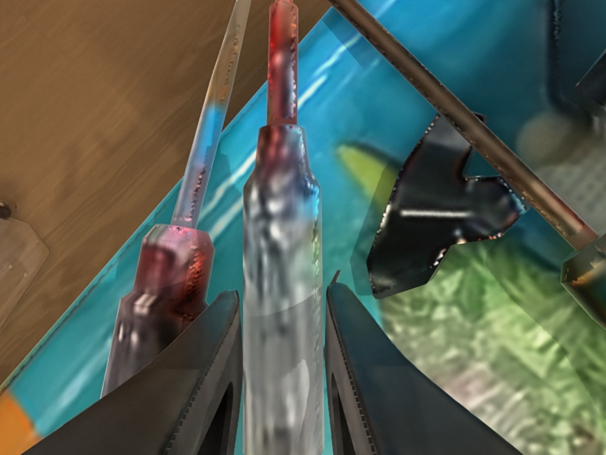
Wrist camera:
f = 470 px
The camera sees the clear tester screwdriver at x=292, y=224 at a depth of 92 mm.
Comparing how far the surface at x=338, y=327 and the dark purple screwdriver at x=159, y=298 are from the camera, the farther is the dark purple screwdriver at x=159, y=298.
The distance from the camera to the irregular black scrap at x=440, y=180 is 123 mm.
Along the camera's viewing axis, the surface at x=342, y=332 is 73 mm out.
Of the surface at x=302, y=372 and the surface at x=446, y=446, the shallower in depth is the surface at x=446, y=446.
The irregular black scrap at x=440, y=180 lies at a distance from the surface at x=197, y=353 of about 81 mm.
